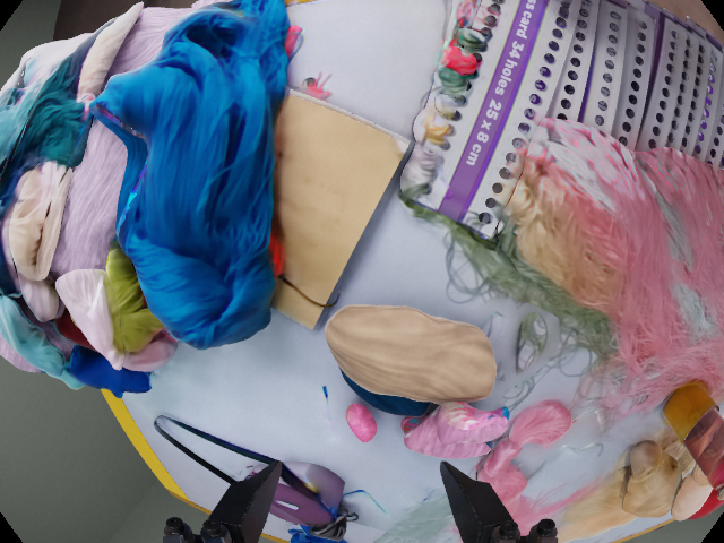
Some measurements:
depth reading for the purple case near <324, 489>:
0.37m
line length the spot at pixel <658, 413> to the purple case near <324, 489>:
0.54m
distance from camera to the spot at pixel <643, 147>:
0.16m
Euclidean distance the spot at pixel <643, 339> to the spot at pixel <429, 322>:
0.26m
